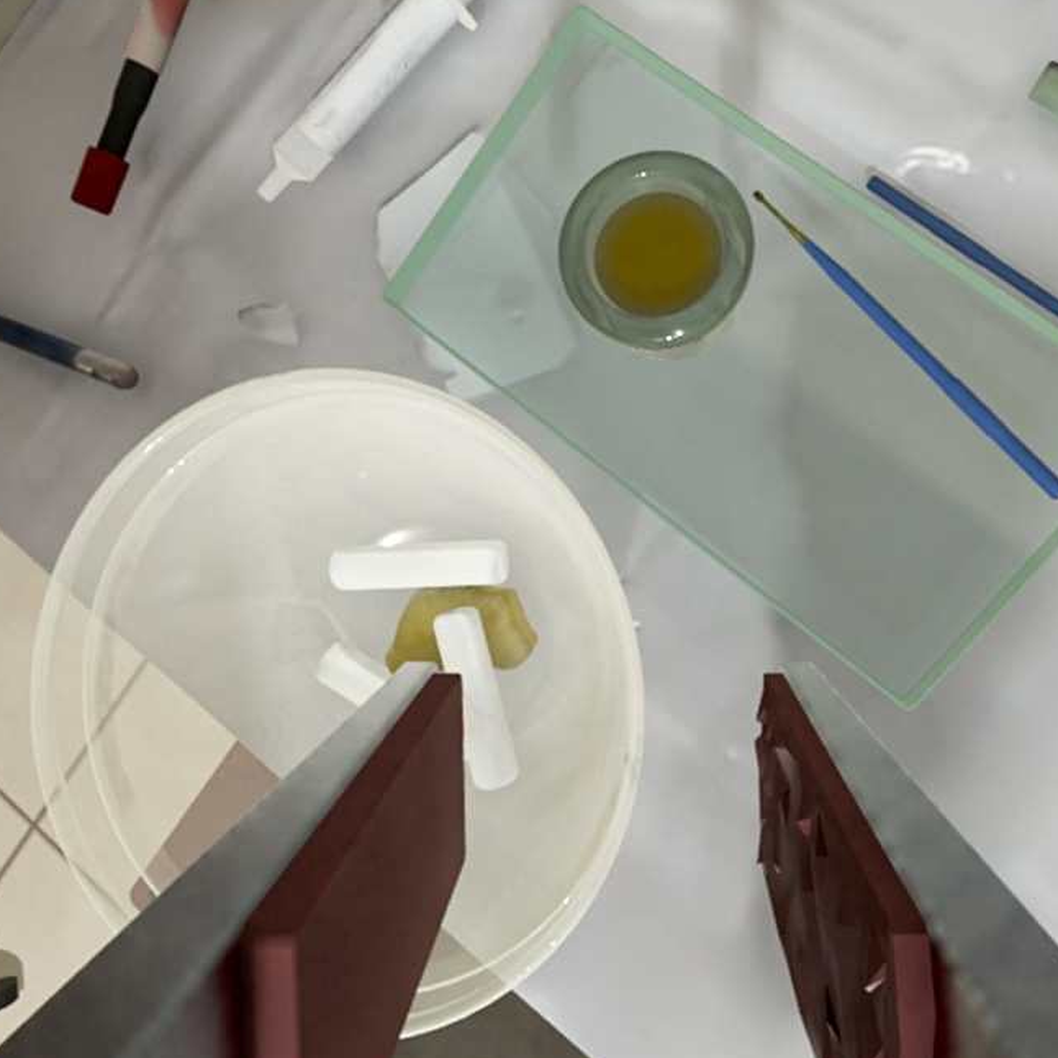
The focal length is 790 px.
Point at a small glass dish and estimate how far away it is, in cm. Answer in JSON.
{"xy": [672, 266], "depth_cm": 14.9}
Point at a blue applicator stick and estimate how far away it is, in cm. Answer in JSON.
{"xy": [919, 212], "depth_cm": 17.1}
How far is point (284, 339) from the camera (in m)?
0.198
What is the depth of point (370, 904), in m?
0.055
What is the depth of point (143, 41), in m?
0.199
